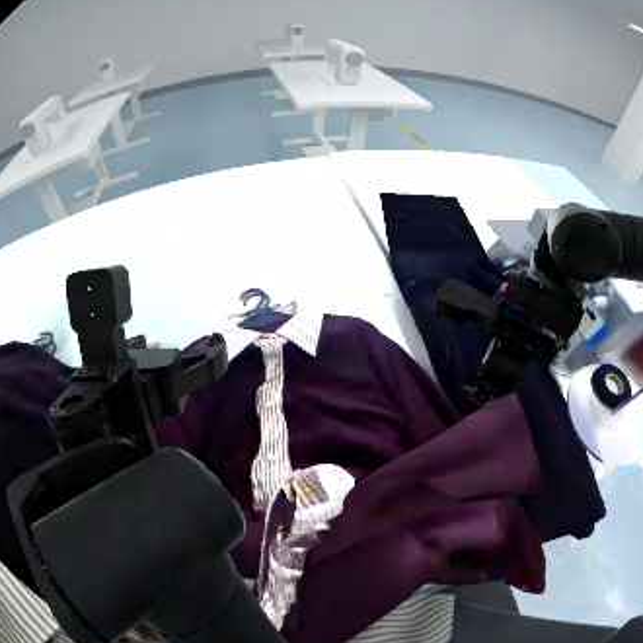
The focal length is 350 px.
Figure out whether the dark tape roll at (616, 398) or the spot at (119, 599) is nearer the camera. The spot at (119, 599) is nearer.
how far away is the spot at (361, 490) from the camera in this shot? That's 42.5 centimeters.
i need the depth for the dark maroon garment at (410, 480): Estimated at 40.6 centimeters.
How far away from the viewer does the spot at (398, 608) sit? Approximately 36.5 centimeters.
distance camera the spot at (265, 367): The depth is 57.8 centimeters.
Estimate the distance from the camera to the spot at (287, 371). The spot at (287, 371) sits about 58.4 centimeters away.
